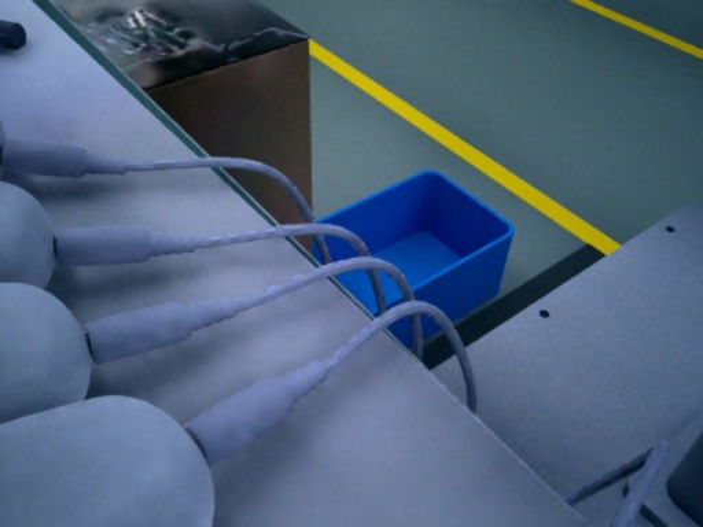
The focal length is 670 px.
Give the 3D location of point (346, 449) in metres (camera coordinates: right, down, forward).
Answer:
(-0.001, 0.044, 0.157)

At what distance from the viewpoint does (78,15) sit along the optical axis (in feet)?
2.224

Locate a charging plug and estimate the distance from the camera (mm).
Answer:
[214, 439], 140 mm

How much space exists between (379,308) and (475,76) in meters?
1.659

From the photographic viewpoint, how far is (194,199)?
222 mm

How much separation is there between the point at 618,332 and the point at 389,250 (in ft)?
2.330

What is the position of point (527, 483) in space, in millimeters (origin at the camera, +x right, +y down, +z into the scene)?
(40, 50, 152)

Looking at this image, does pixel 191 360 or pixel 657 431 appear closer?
pixel 191 360

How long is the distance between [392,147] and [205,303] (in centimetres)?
140.2

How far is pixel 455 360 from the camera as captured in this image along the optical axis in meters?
0.573

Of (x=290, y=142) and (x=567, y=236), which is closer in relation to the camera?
(x=290, y=142)

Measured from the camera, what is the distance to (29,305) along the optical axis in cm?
14.8

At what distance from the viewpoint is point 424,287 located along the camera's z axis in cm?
102.7

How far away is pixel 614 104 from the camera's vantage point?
67.04 inches

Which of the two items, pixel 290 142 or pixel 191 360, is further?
pixel 290 142

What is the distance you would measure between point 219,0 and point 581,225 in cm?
91.6

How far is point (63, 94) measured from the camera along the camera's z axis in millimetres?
267

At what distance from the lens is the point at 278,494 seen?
149mm
